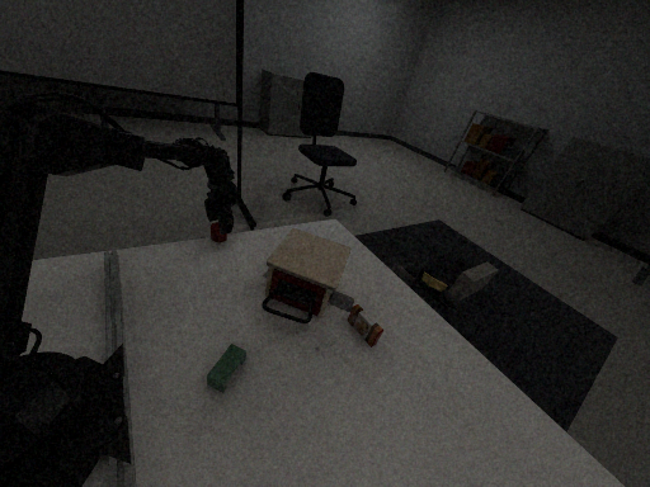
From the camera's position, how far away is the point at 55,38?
116.4 centimetres

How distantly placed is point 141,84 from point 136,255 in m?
1.40

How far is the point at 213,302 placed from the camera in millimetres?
509

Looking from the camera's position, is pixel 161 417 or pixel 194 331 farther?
pixel 194 331

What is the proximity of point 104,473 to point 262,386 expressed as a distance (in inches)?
7.77

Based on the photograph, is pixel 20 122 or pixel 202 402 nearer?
pixel 20 122

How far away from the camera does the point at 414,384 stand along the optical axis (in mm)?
459

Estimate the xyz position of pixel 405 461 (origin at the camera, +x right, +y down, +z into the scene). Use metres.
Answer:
(0.119, 0.322, 0.363)

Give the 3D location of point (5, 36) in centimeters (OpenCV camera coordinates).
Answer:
(-142.7, -92.8, 109.4)

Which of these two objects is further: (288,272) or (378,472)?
(288,272)

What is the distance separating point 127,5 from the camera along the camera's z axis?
1.21m

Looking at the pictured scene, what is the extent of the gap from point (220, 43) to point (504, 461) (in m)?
2.09

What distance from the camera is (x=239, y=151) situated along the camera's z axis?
188.8 cm

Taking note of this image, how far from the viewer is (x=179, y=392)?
0.37 meters

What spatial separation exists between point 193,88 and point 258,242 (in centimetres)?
142.4

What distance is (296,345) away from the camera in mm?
471

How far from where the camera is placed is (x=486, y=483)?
1.186ft
